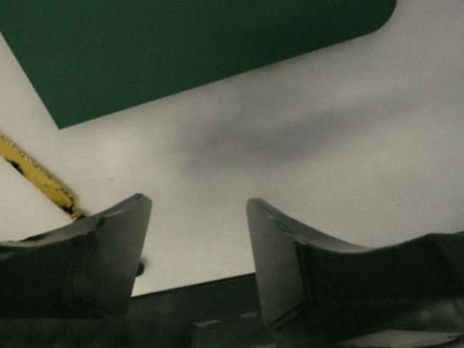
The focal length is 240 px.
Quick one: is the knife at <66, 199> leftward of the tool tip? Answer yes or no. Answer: yes
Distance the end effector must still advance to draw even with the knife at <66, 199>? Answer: ~2.9 cm
